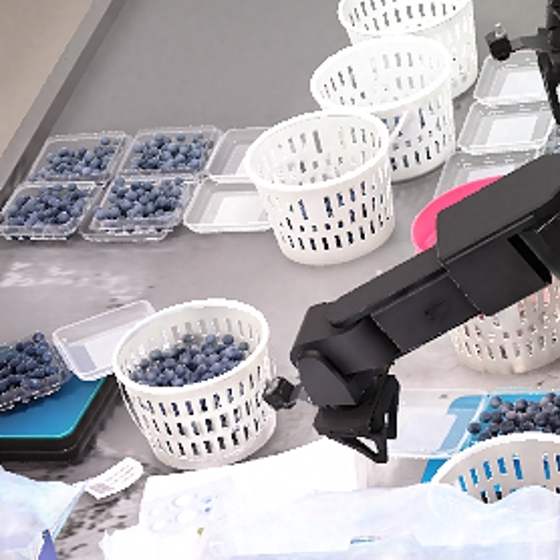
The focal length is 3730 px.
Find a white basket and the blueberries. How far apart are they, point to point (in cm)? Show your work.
White basket: pixel (270, 196), depth ≈ 450.1 cm
Blueberries: pixel (142, 208), depth ≈ 466.0 cm
Difference across the image ≈ 17.8 cm
Depth difference = 466.0 − 450.1 = 15.9 cm
Straight-line distance = √(difference across the image² + depth difference²) = √(17.8² + 15.9²) = 23.9 cm
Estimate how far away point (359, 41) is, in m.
4.89
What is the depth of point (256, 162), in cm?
457.0
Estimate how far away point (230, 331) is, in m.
4.45
